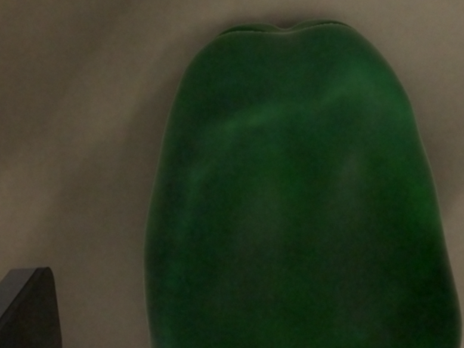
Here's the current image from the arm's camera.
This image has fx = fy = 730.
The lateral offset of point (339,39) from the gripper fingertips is 15 millimeters to the right.
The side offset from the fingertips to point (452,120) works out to 53 millimeters to the right.
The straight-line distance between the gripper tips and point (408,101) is 49 millimeters.
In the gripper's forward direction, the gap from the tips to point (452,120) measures 58 millimeters.
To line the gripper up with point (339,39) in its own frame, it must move 51 millimeters up.
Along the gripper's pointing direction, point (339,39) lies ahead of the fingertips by 12 millimeters.
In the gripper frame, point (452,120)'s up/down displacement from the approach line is 23 millimeters up.
